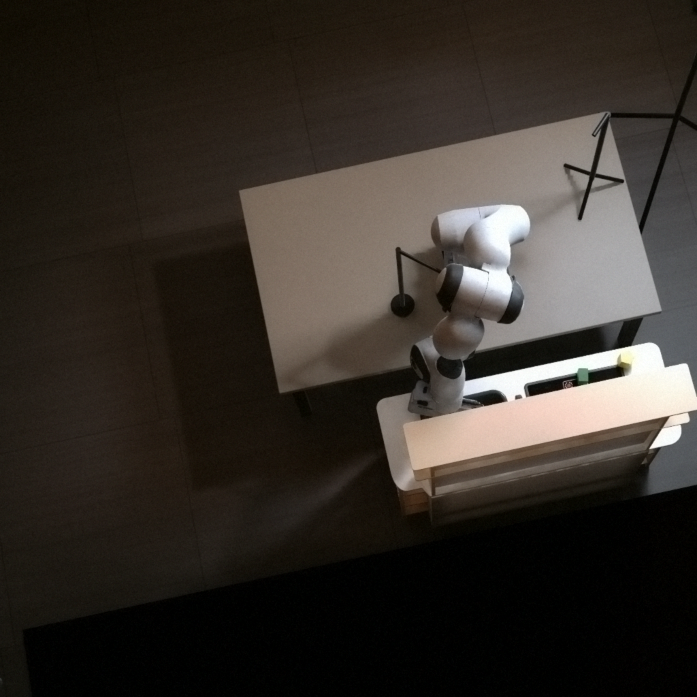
Q1. If I'm looking through this camera, how far away is the point at (691, 209)?
A. 3.42 metres B. 4.92 metres C. 7.07 metres
A1. B. 4.92 metres

Q2. Compute the depth of the point at (191, 256) in camera coordinates.
A. 4.98 metres B. 2.96 metres C. 8.36 metres D. 14.04 metres
A2. A. 4.98 metres

Q3. Where along the depth axis is the point at (91, 342), counting from the camera?
A. 3.14 metres B. 2.00 metres C. 7.70 metres D. 4.92 metres
A3. D. 4.92 metres

Q4. Estimate the camera's range to the point at (528, 525).
A. 9.26 metres B. 18.38 metres C. 4.67 metres
A4. C. 4.67 metres

Q5. Depth to the point at (94, 160), please.
A. 5.09 metres B. 7.16 metres
A5. A. 5.09 metres

Q6. The point at (105, 670): less than 2 metres from camera?
A. No B. Yes
A6. A. No

